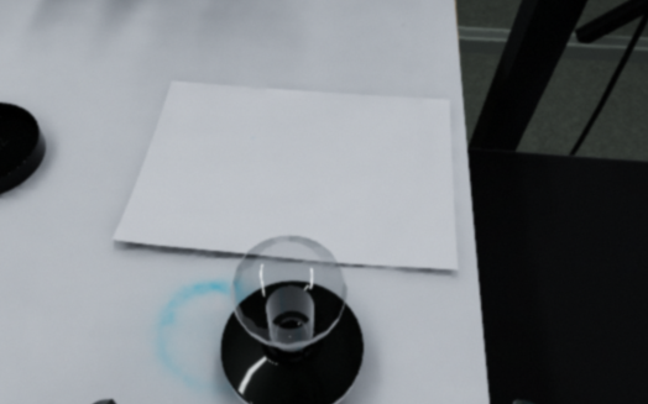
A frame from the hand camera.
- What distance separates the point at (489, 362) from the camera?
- From the viewpoint of this photo, the point at (489, 362) is 0.393 metres away.
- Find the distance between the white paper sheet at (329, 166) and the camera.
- Measured from the camera, the white paper sheet at (329, 166) is 0.263 metres away.
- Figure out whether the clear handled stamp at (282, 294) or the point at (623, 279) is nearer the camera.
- Measured from the camera, the closer of the point at (623, 279) and the clear handled stamp at (282, 294) is the clear handled stamp at (282, 294).
